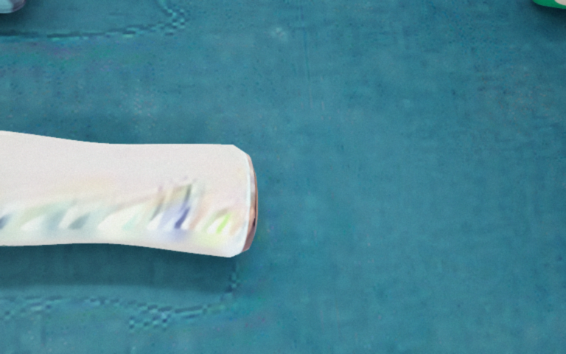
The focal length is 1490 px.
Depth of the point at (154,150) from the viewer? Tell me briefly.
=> About 33.8 inches from the camera.
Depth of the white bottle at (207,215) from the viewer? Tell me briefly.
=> 33.5 inches or so.
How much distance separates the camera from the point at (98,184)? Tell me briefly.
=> Looks like 33.0 inches.
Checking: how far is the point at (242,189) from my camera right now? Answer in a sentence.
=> It's about 33.6 inches away.
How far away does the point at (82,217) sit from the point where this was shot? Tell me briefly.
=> 33.0 inches from the camera.
